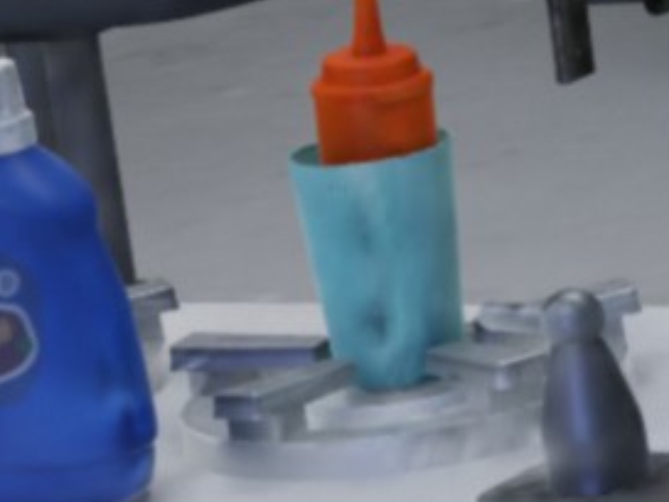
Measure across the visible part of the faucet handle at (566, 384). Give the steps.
True span ~ 5.3 cm
Edge pixels: (537, 305), (607, 494)
Span in pixels = sqrt((607 - 537)**2 + (494 - 305)**2) = 202 px
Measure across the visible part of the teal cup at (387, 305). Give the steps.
True span ~ 6.8 cm
Edge pixels: (370, 162), (397, 388)
Span in pixels = sqrt((397 - 370)**2 + (388 - 162)**2) = 228 px
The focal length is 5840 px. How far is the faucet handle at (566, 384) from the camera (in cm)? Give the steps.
Depth = focal length * true span / span in pixels = 5840 * 5.3 / 202 = 153.2 cm
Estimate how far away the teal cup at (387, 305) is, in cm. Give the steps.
Depth = focal length * true span / span in pixels = 5840 * 6.8 / 228 = 174.2 cm
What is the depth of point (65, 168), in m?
1.64
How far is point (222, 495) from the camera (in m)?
1.64
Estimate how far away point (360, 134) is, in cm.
166.1
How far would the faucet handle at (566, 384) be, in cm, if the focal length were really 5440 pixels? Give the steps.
Depth = focal length * true span / span in pixels = 5440 * 5.3 / 202 = 142.7 cm
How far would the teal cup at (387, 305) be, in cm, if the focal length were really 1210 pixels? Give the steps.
Depth = focal length * true span / span in pixels = 1210 * 6.8 / 228 = 36.1 cm
